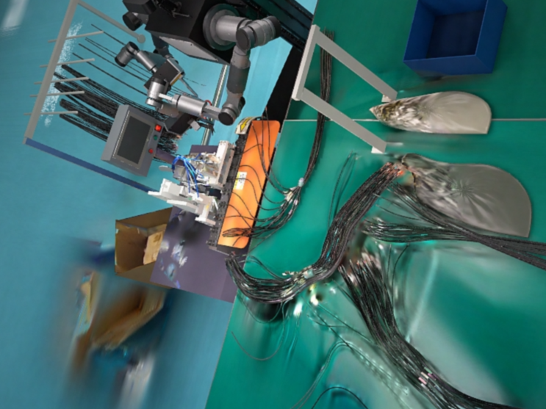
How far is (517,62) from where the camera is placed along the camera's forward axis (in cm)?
206.0

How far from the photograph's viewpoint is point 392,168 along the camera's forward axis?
2201mm

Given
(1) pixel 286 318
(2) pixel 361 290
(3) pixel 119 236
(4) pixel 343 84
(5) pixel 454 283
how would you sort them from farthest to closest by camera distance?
(3) pixel 119 236
(4) pixel 343 84
(1) pixel 286 318
(2) pixel 361 290
(5) pixel 454 283

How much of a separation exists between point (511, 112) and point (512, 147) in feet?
0.363

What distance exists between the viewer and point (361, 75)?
217.1 cm

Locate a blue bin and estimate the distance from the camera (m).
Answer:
(438,37), 2.273 m

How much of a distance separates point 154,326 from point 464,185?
7.214 feet

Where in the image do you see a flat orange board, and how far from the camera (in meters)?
[234,223], 2.610 meters

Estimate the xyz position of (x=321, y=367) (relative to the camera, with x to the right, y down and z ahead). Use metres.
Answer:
(0.151, 0.508, 2.184)

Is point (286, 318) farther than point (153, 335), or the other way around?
point (153, 335)

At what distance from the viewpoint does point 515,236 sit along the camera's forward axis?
1895 millimetres

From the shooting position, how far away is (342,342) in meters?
2.156

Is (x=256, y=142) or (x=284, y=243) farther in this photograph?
(x=256, y=142)

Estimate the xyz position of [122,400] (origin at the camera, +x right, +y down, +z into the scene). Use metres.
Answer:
(-0.804, 1.047, 3.735)

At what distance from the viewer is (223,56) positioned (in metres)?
2.480

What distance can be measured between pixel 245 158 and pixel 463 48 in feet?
2.974

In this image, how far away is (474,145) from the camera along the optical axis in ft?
6.780

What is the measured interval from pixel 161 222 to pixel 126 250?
0.228 meters

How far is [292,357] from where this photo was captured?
7.446ft
